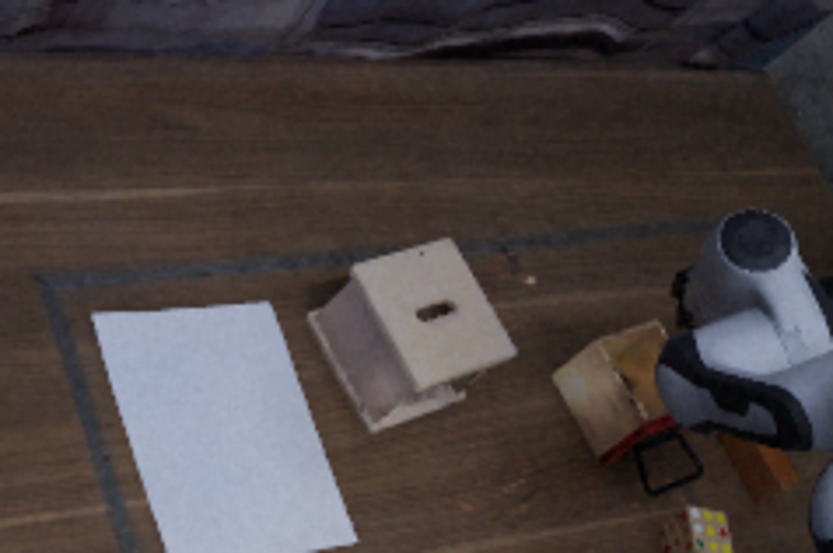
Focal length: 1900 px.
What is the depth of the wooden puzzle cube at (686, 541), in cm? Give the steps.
Real size ≈ 7.9 cm
Edges: (661, 551), (727, 527)
Size in pixels = √((727 − 661)² + (551 − 527)²) = 70 px
Depth = focal length × real size / size in pixels = 1900 × 7.9 / 70 = 214.4 cm
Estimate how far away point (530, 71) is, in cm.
250.0
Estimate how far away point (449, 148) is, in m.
2.33
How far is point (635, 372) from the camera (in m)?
2.27
